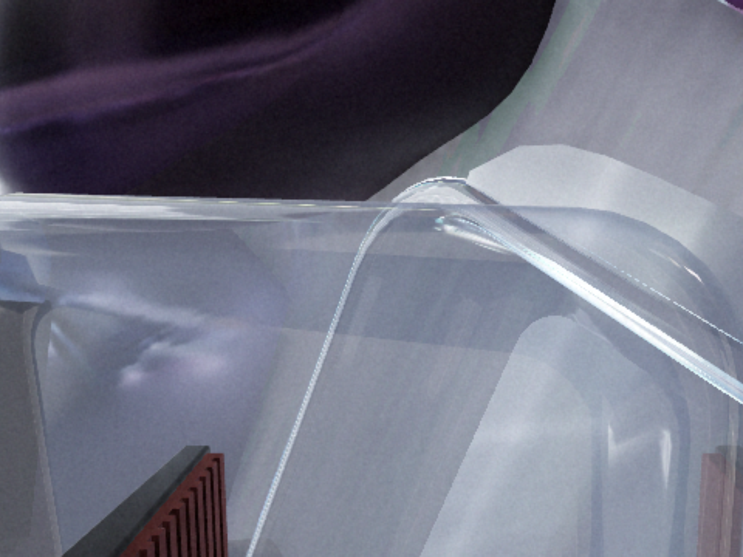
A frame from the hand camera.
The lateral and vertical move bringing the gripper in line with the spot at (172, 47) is 6.0 centimetres left and 8.7 centimetres up.
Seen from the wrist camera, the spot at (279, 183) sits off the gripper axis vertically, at 5.8 centimetres up.
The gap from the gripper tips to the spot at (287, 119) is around 8.5 centimetres.
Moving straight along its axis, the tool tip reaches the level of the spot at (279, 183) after 5.6 centimetres.
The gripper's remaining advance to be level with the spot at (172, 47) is 1.6 centimetres.
